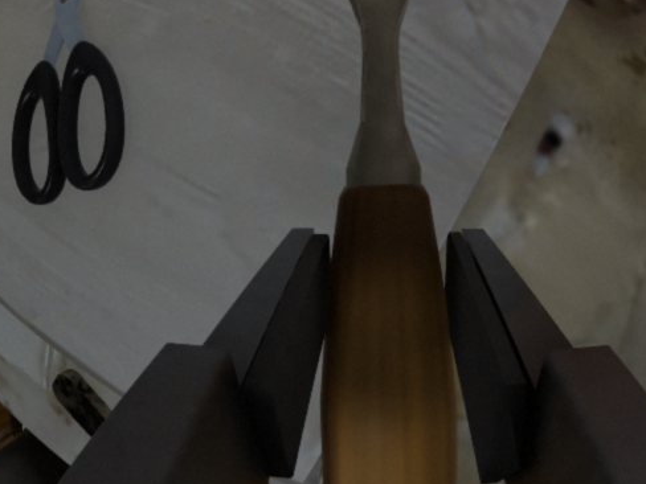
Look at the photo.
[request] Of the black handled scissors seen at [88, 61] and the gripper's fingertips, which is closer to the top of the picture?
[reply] The black handled scissors seen at [88, 61] is nearer the top of the picture than the gripper's fingertips.
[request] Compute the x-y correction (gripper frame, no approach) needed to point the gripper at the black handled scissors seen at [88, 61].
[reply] It's 13.4 cm left and 5.8 cm up in the gripper's frame.
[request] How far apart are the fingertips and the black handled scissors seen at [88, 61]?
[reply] 17.1 cm from the fingertips.
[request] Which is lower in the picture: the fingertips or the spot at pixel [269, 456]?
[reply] In the picture, the spot at pixel [269, 456] appears lower than the fingertips.
